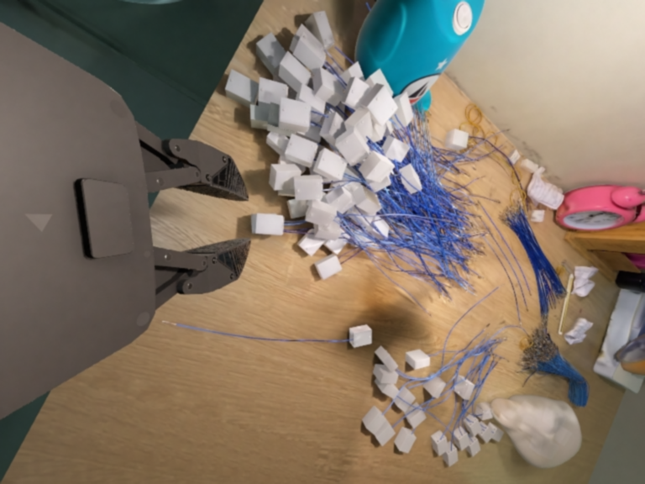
[request] Please tell me the depth of the pink alarm clock @ (578,201) as seen from the camera. (in m) Just the number.
[reply] 0.406
[request] I'm trying to tell which is farther from the camera, point (631,395) or the white rectangular block @ (270,223).
[reply] point (631,395)
[request] Tell me whether point (201,252) is closer to the camera than point (509,207).
[reply] yes
[request] Estimate depth: point (317,206). (in m) Just the number.
[reply] 0.242
[request] Distance from the white rectangular block @ (270,223) to point (520,331)? (in m) Just the number.
[reply] 0.621
[request] How far away does point (520,331) sit from the point where this was shot? (in m) Just the number.
[reply] 0.472
[request] Which has more distance from the camera: point (363,334) or point (138,310)?
[reply] point (363,334)
